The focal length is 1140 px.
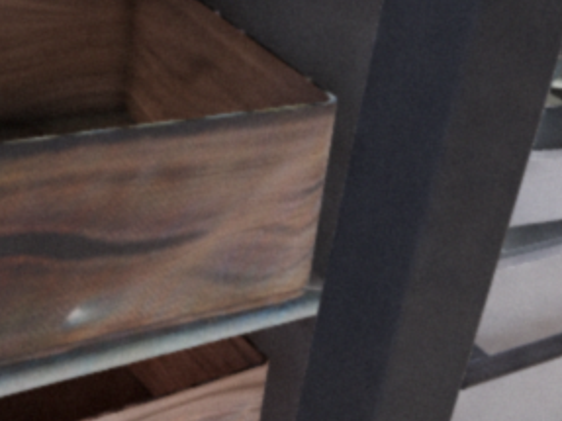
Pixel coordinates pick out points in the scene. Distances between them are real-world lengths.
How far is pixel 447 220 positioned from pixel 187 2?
378 millimetres

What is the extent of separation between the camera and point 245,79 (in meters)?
0.61

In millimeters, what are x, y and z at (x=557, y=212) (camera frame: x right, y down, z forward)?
(168, 1, 690)

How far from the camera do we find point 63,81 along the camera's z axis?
2.311ft

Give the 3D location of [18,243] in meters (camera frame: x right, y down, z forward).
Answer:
(-0.110, 0.014, 0.480)

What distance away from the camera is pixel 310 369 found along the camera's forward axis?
35.1 cm

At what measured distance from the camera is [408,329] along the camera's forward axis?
315 mm

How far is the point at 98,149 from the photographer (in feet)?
1.57

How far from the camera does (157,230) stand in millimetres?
519

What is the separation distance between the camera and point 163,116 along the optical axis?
698 millimetres

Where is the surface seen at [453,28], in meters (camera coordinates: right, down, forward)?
(0.042, -0.044, 0.276)

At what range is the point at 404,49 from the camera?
0.957 ft

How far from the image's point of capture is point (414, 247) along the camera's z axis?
30.1cm
